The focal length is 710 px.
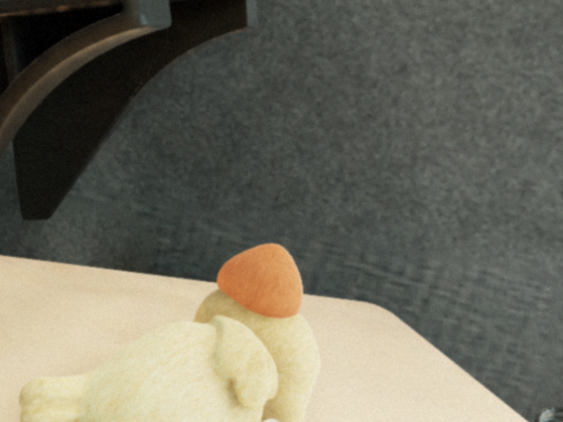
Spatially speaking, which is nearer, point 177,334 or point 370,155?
point 177,334

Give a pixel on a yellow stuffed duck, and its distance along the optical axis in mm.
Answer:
(243, 358), 114 mm

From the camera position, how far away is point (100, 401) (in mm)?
103

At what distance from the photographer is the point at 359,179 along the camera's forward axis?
32.8 cm

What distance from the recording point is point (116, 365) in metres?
0.109

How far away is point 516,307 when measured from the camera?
32.7 cm

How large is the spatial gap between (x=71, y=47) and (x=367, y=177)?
0.193 metres

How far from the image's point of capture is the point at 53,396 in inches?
4.01

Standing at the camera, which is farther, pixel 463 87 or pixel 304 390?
pixel 463 87

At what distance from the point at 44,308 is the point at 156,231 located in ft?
0.606

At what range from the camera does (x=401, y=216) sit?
0.328 m

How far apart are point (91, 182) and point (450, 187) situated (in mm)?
172

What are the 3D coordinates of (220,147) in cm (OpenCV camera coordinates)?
(-2.9, -3.0, 33.6)

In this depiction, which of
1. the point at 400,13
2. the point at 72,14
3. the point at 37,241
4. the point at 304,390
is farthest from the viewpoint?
the point at 37,241

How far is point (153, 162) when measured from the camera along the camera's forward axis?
1.123 ft

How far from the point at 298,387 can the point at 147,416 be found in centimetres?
4.5

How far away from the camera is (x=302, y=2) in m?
0.318

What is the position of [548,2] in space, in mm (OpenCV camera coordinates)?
(109, -86, 302)
